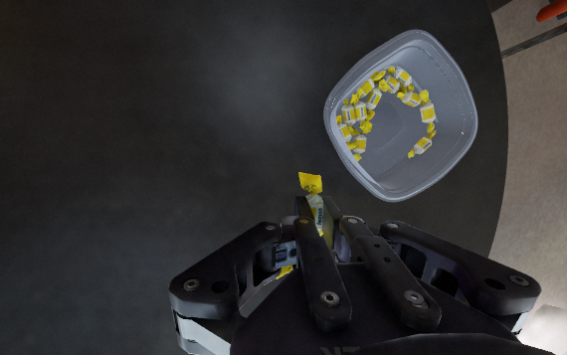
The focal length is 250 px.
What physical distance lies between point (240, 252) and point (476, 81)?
1.387ft

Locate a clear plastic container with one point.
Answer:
(406,130)

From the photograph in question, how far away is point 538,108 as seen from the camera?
117.7cm

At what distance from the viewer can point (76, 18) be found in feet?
1.011

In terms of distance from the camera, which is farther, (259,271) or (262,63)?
(262,63)

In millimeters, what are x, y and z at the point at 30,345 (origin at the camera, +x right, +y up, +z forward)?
(-378, -252, 342)

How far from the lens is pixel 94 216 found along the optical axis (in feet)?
1.091

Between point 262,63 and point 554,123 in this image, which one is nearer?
point 262,63

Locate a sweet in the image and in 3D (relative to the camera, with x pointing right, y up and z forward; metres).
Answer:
(364, 128), at (0.106, 0.062, 0.335)

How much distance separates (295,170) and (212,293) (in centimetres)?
28.2

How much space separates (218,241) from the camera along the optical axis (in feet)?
1.152

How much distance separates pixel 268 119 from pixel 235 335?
0.300 meters

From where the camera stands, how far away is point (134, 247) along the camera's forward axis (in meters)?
0.342

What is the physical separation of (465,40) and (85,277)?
0.627 m

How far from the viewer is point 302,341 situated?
0.206ft

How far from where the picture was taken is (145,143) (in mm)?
329

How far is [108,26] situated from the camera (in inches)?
12.29

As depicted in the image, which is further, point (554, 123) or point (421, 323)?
point (554, 123)

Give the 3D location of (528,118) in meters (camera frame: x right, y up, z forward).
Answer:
(1.127, 0.262, 1.177)
